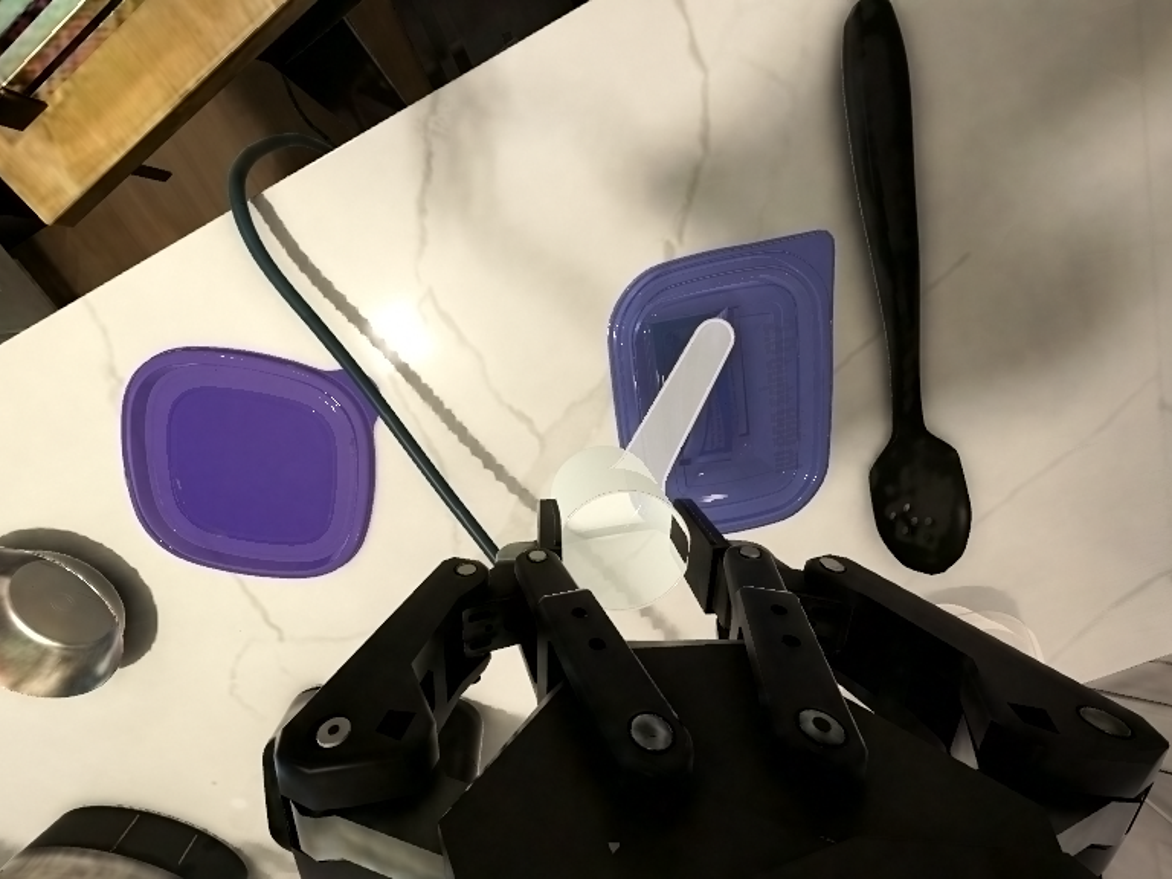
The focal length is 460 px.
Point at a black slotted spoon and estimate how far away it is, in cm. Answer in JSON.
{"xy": [920, 481], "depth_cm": 34.3}
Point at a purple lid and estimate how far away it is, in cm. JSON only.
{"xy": [217, 438], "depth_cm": 32.5}
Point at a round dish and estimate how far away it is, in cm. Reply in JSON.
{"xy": [17, 621], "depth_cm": 37.1}
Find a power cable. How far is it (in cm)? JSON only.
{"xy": [302, 312], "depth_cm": 26.7}
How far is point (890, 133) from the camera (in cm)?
26.0
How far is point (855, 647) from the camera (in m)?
0.12
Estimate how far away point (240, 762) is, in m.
0.42
